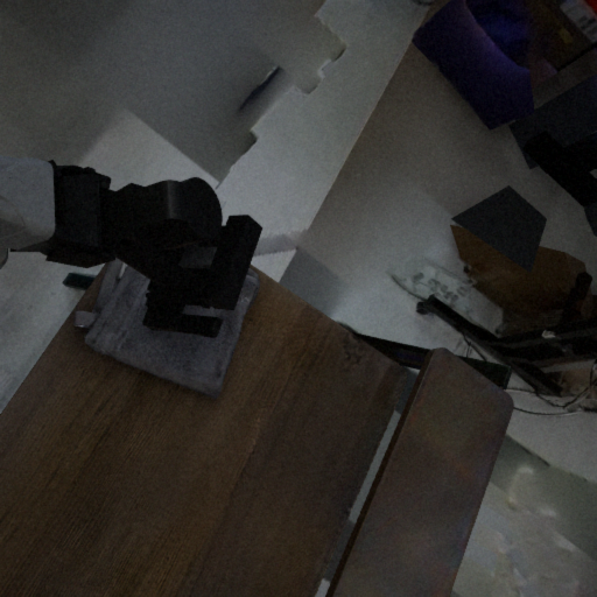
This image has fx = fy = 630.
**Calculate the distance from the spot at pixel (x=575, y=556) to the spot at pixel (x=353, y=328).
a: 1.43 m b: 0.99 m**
b

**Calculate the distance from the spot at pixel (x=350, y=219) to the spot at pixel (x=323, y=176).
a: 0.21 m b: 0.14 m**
b

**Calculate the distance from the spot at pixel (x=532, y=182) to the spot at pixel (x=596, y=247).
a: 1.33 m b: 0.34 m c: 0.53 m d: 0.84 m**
b

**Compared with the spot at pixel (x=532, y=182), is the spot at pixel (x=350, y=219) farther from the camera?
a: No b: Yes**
a

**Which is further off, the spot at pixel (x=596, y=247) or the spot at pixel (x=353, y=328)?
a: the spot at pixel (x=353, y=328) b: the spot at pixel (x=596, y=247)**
b

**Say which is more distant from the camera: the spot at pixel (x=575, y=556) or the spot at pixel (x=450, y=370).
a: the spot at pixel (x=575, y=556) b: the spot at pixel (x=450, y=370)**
a

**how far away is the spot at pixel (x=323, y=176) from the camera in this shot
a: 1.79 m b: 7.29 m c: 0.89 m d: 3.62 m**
a

